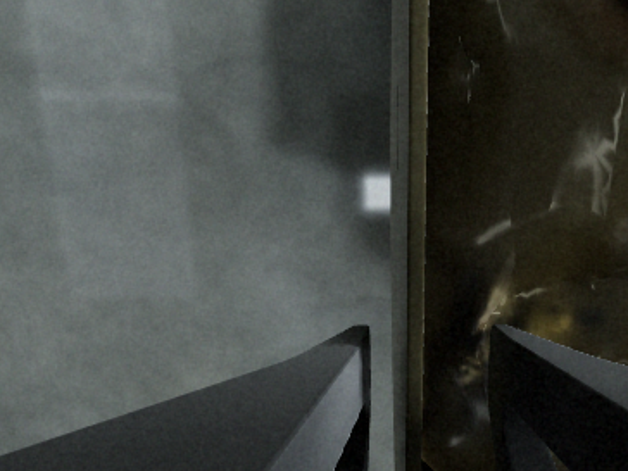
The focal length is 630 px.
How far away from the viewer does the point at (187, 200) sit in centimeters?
25.0cm.
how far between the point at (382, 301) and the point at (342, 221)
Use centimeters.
3.6cm.
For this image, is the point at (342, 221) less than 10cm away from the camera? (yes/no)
No.
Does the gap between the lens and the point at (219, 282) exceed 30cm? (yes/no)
No.
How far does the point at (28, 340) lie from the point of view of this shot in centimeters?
27.5cm.
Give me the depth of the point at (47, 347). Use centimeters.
27.5cm.
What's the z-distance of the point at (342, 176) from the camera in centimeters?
24.0cm.
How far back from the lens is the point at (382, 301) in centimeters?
25.3cm.
